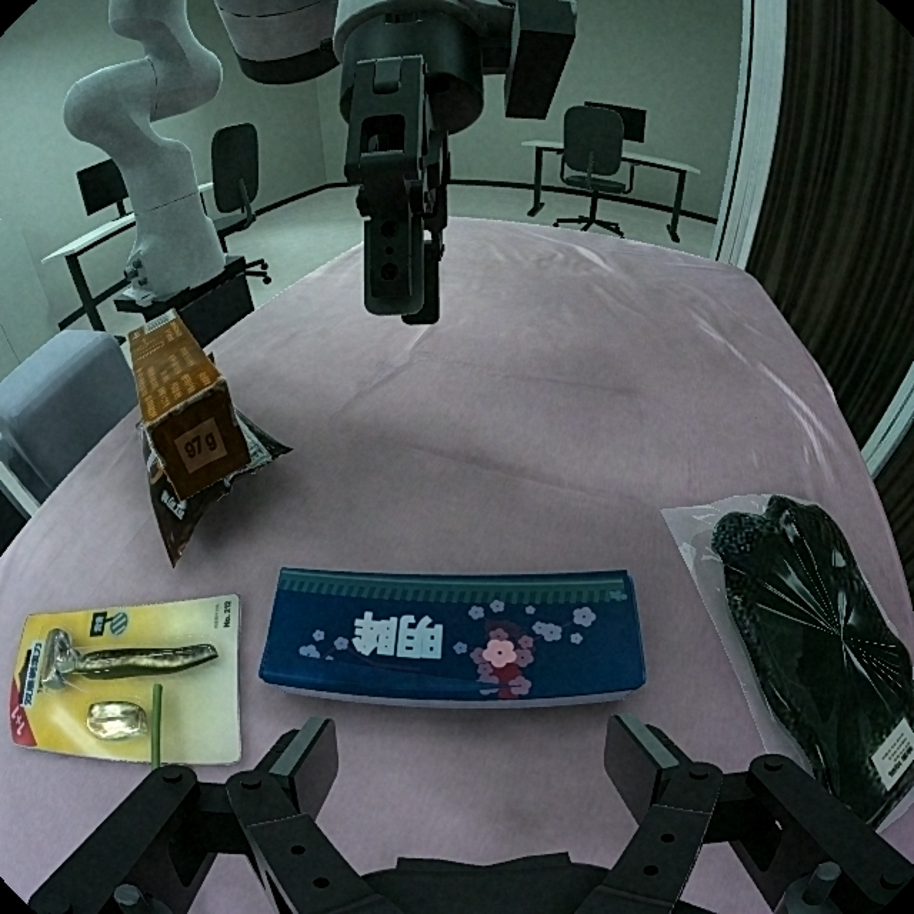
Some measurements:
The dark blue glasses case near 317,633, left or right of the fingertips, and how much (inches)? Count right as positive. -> -2.5
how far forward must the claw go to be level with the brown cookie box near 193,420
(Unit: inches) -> 2.0
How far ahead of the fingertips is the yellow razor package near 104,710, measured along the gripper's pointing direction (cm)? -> 3.1
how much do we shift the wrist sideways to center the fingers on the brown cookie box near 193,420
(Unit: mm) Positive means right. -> -133
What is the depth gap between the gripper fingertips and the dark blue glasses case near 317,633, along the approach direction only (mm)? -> 47
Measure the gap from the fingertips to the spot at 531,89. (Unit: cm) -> 29.9
